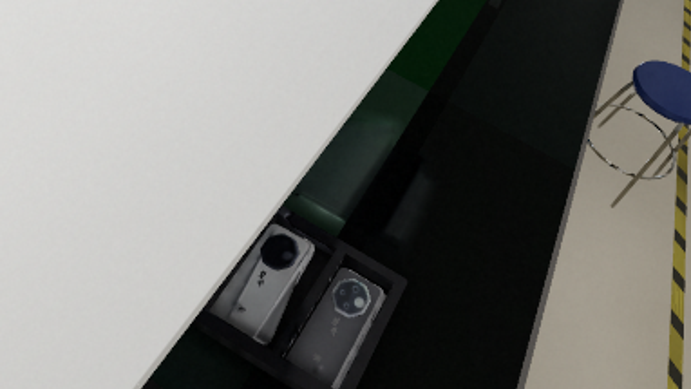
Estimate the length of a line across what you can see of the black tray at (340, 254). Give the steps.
Actual size ≈ 21.7 cm
Edge pixels: (265, 370), (345, 244)
Apparent size = √((345 - 265)² + (370 - 244)²) = 149 px
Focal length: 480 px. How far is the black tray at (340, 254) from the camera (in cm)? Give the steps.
Depth = focal length · actual size / apparent size = 480 · 21.7 / 149 = 69.9 cm
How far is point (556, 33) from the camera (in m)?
1.35
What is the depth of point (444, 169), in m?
0.97
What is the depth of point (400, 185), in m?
0.92
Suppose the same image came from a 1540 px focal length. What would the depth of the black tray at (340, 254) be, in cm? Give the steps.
Depth = focal length · actual size / apparent size = 1540 · 21.7 / 149 = 224.3 cm
